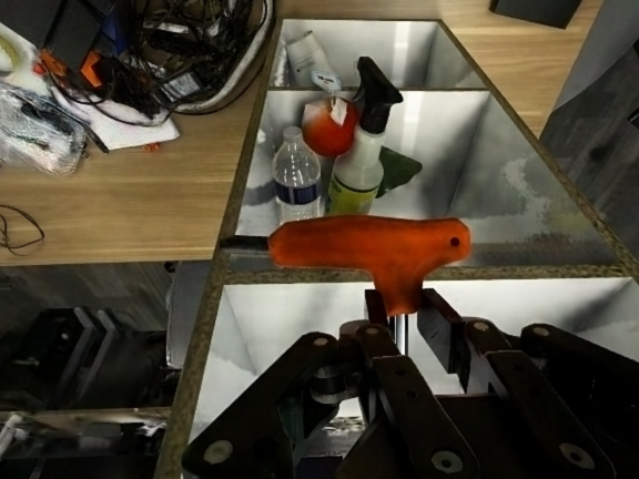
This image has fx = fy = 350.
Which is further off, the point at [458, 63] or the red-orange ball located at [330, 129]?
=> The point at [458, 63]
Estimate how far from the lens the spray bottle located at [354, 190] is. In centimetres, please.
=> 45.7 cm
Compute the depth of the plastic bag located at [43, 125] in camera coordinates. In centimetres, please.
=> 80.5 cm
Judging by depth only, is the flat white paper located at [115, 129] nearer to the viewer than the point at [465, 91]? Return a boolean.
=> False
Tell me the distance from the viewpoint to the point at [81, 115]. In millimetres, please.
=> 801 mm
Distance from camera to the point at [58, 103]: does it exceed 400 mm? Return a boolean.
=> True
